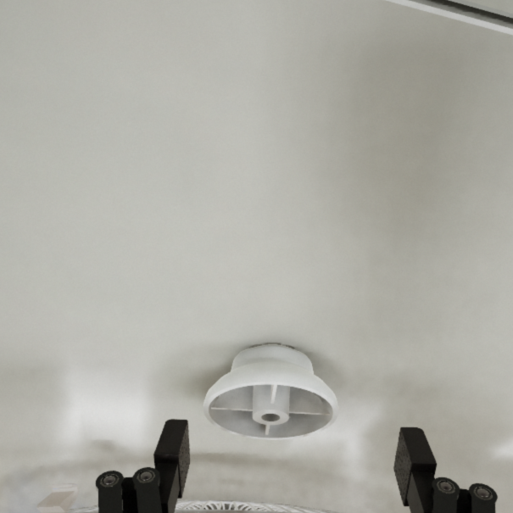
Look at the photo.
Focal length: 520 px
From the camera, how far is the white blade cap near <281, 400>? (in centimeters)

19.4 centimeters

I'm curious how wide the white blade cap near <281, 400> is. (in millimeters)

45 millimeters

